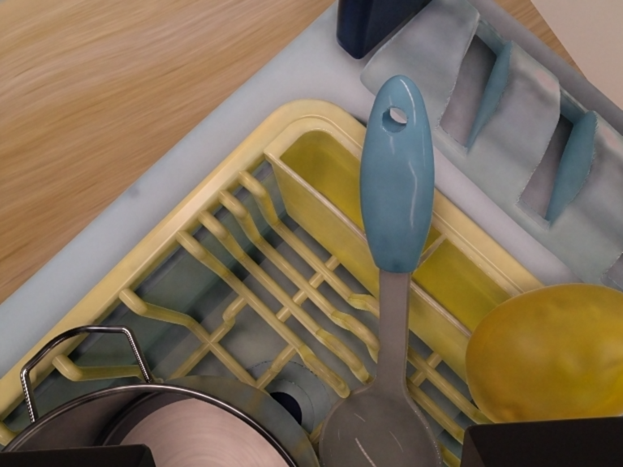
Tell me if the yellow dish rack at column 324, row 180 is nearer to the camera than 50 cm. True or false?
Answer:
True.
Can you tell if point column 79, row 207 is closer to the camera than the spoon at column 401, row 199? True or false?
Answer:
False.
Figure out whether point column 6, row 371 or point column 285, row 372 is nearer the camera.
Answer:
Point column 6, row 371.
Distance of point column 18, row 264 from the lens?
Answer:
25.9 cm.
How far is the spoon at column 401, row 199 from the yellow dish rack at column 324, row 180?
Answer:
6.1 cm.
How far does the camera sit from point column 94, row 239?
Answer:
17.0 cm.
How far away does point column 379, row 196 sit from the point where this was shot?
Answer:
14.4 cm.
